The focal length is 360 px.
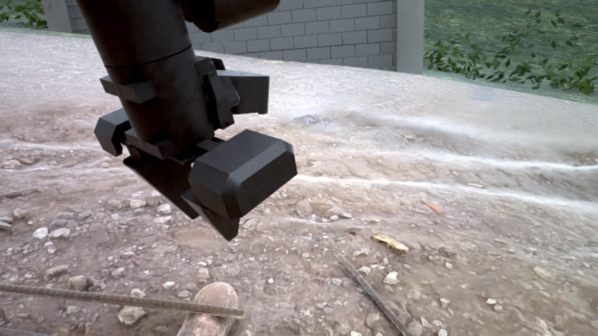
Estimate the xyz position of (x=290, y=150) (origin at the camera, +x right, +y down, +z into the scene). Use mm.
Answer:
(-5, -11, 234)

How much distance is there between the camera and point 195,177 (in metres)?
0.221

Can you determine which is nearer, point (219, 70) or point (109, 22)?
point (109, 22)

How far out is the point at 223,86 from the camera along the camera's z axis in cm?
26.5

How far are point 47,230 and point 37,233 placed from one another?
13mm

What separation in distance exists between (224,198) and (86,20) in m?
0.130

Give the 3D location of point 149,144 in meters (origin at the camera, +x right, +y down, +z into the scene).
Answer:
(-0.101, -0.016, 0.245)

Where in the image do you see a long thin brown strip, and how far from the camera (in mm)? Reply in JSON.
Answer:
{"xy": [365, 283], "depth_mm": 498}

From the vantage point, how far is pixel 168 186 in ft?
1.022

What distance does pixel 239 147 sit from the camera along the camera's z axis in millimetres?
229

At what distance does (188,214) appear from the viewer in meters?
0.330

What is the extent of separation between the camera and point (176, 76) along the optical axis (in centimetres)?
22.9

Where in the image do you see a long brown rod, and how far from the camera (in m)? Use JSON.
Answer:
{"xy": [78, 294], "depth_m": 0.383}

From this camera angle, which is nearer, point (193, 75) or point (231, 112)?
point (193, 75)

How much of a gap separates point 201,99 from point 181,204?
114 mm

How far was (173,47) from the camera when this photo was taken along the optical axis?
0.222m

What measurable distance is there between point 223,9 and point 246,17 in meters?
0.028

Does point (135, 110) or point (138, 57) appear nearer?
point (138, 57)

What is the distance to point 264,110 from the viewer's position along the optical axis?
301mm
